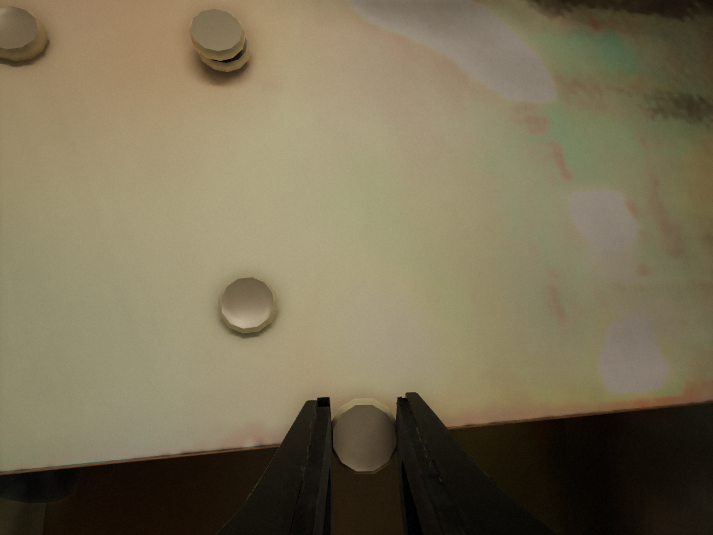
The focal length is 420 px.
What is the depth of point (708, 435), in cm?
60.8
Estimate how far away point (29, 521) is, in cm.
65.2
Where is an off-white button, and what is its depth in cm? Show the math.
Location: (369, 443)
Edges: (362, 398), (365, 473)
Size in pixels = √((365 - 362)² + (473 - 398)²) = 75 px
Real size ≈ 1.6 cm
Depth = focal length · real size / size in pixels = 420 · 1.6 / 75 = 9.0 cm
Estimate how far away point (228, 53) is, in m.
0.128
